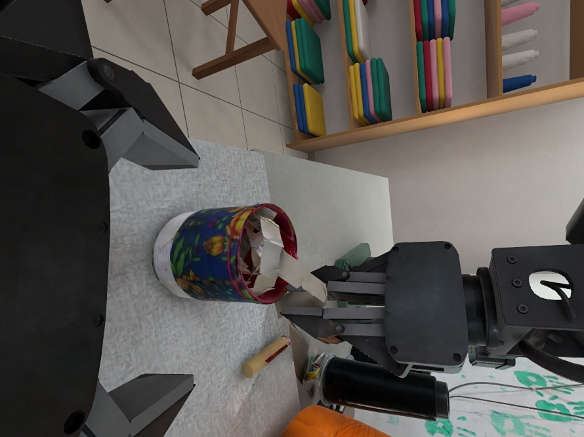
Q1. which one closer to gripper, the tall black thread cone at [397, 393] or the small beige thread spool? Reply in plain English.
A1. The closer one is the small beige thread spool.

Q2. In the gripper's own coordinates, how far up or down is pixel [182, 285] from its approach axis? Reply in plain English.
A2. Move 0.016 metres down.

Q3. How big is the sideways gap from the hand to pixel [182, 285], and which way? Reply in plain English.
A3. Roughly 0.037 metres left for pixel [182, 285].

